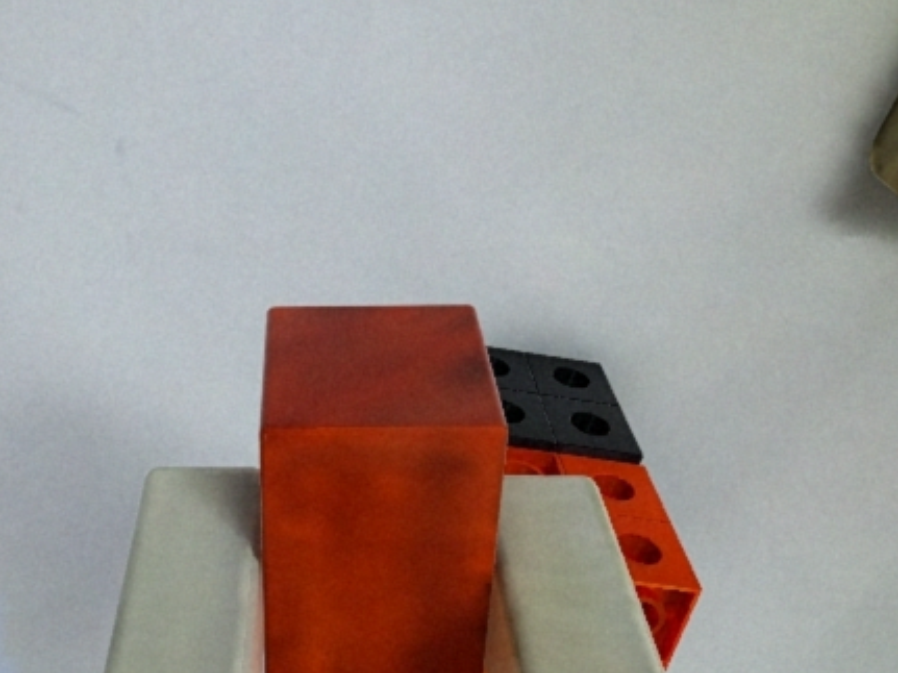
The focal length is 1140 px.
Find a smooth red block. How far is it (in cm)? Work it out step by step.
Location: (351, 490)
Endpoints: (262, 544), (495, 544)
Size in the image = 495 - 262 = 233 px
Physical size ~ 2.8 cm
Distance from the camera = focal length * physical size / size in the image = 1140 * 2.8 / 233 = 13.7 cm
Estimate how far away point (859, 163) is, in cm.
25.2
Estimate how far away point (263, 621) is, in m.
0.14
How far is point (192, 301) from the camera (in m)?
0.27
